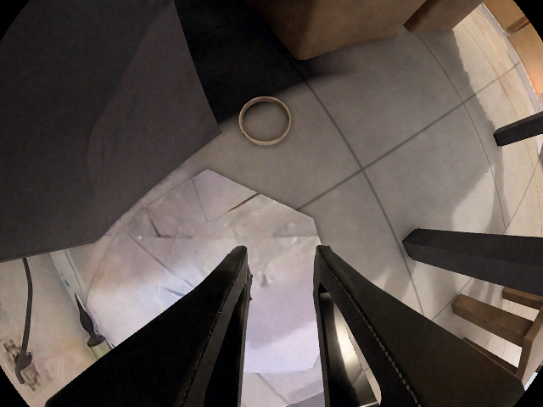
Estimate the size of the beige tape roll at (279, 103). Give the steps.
True span ≈ 8.6 cm
Edges: (239, 120), (291, 120)
Span in the image = 291 - 239 = 52 px
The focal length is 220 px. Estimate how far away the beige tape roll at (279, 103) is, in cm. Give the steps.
Depth = focal length × true span / span in the image = 220 × 8.6 / 52 = 36.4 cm
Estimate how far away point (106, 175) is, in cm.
21.0
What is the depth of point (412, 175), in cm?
36.9
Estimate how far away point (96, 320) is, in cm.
35.1
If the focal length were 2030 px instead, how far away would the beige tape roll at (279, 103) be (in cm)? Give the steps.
Depth = focal length × true span / span in the image = 2030 × 8.6 / 52 = 335.7 cm
